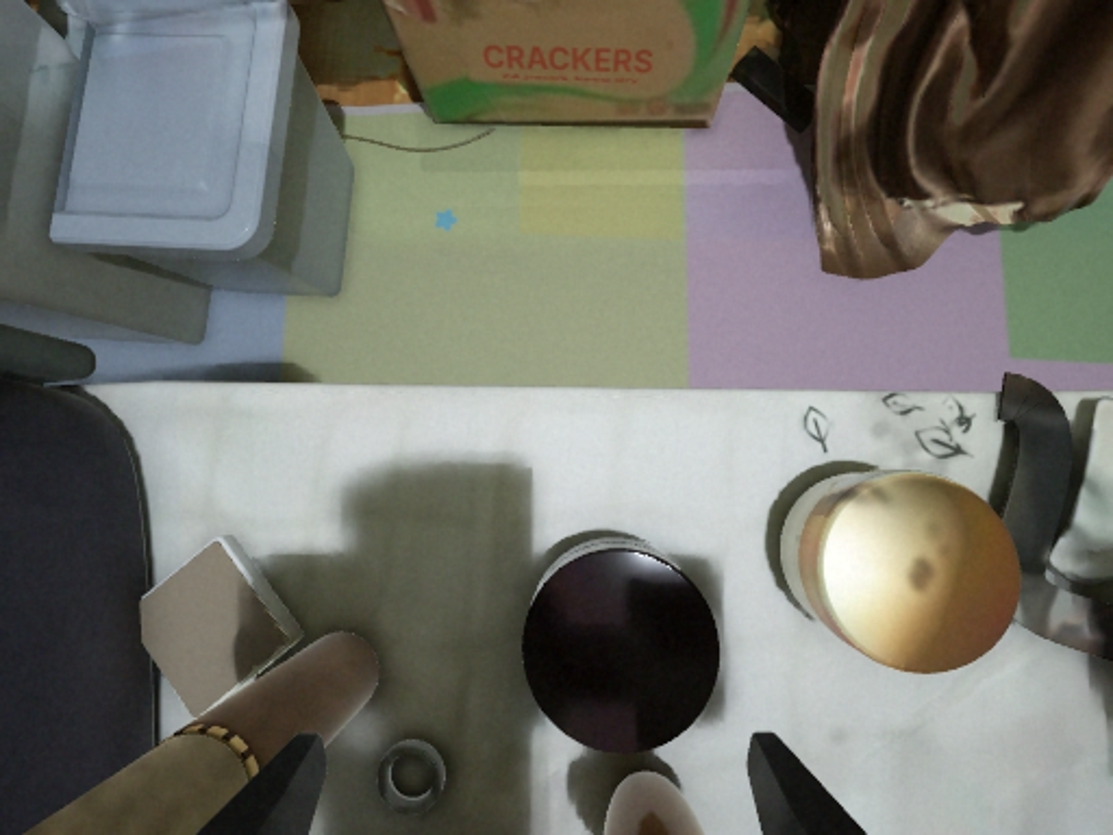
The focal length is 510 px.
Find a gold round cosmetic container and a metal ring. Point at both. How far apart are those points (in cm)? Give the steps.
Gold round cosmetic container: pixel (922, 549), depth ≈ 17.9 cm
Metal ring: pixel (418, 807), depth ≈ 21.1 cm
Gap in the image plane ≈ 21.8 cm
Depth gap = 21.1 - 17.9 = 3.2 cm
Total distance = √(gap in the image plane² + depth gap²) = √(21.8² + 3.2²) = 22.0 cm
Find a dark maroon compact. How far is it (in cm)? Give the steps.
Pixel: (618, 690)
Edge pixels: (620, 543), (620, 754)
Span in the image = 754 - 543 = 211 px
Physical span ≈ 7.5 cm
Depth = focal length × physical span / span in the image = 510 × 7.5 / 211 = 18.1 cm
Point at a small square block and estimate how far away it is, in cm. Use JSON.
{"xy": [183, 622], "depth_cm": 22.0}
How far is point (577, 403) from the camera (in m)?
0.23
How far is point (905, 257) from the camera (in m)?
0.61
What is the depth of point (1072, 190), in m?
0.55
